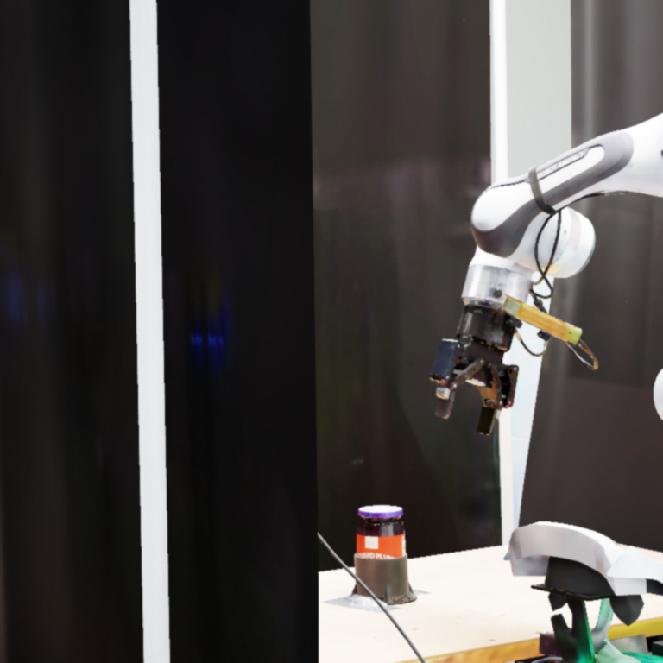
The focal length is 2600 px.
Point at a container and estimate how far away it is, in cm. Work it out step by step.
Pixel: (383, 541)
Opposite edges: (356, 537), (404, 537)
Size in the image = 404 - 356 = 48 px
Real size: about 7.2 cm
Depth = focal length * real size / size in the image = 2600 * 7.2 / 48 = 390.0 cm
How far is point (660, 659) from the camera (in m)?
3.362
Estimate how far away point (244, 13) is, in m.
2.965
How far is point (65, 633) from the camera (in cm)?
333.5
